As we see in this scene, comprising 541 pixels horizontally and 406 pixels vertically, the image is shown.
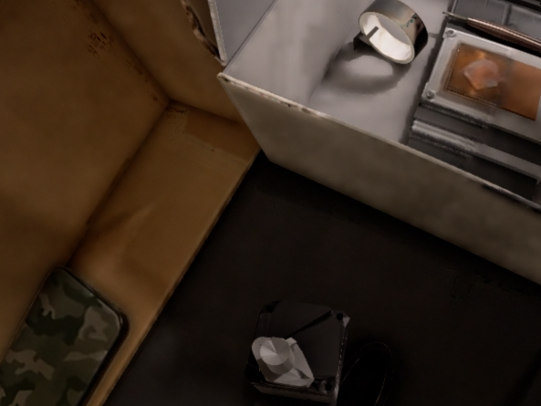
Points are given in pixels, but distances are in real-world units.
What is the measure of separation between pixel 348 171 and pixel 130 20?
0.146 meters

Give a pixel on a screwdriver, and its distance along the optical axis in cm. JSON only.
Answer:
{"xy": [536, 44], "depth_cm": 23.6}

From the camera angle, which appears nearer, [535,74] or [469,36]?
[535,74]

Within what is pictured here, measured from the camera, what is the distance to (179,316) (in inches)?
10.42

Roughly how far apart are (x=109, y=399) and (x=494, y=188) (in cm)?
25.9

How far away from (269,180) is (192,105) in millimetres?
85

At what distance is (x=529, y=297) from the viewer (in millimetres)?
215

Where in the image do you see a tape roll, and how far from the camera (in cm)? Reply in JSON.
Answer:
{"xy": [390, 49], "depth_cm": 28.0}

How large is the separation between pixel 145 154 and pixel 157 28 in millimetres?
115

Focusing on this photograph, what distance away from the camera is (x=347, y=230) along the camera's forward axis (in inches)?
10.09

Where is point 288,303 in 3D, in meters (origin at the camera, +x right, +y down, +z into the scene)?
(0.005, 0.029, 0.124)

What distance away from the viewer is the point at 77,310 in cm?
26.5

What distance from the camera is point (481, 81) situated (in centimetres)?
24.1

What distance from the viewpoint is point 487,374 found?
0.683 ft

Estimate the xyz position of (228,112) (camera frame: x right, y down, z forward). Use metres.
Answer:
(-0.028, -0.061, 0.286)

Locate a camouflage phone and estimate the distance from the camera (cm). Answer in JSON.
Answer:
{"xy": [63, 349], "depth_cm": 25.7}

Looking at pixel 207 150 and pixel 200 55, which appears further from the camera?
pixel 207 150

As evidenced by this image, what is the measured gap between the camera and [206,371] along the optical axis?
9.79 inches

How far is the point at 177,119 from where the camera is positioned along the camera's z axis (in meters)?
0.308

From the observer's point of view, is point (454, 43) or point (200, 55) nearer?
point (200, 55)
